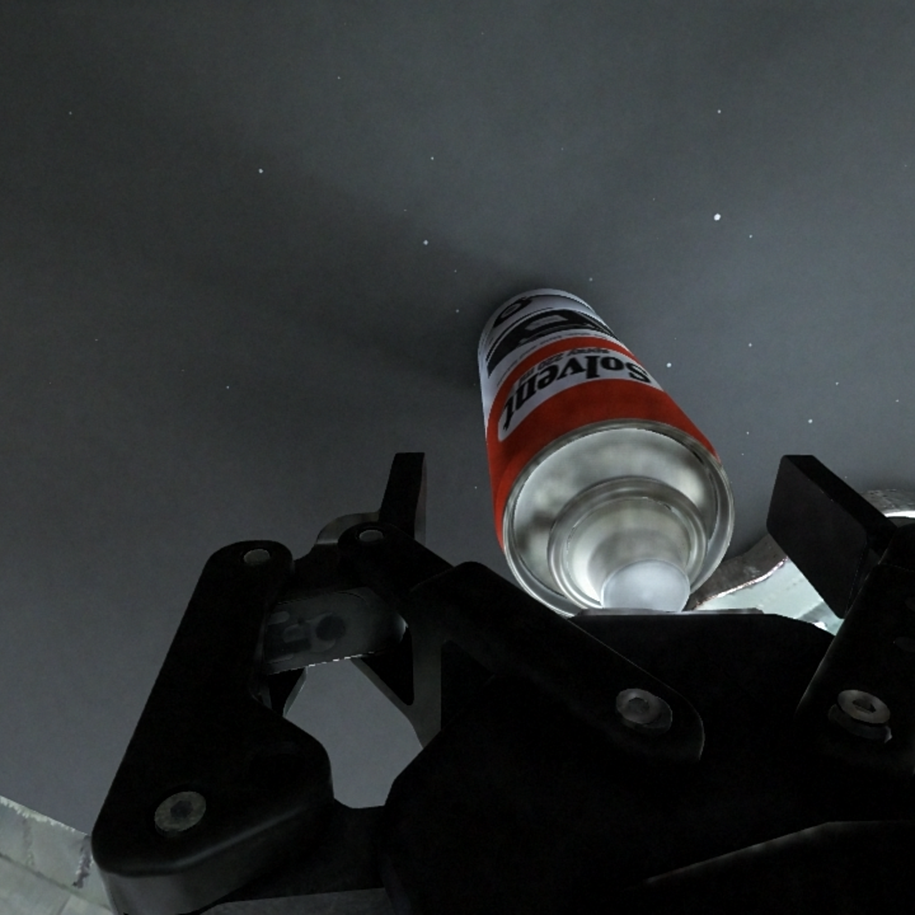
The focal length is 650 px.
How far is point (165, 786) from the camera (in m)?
0.069
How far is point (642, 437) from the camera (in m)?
0.133
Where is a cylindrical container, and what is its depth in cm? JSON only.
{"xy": [586, 502], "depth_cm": 12.6}
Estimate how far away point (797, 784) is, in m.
0.071
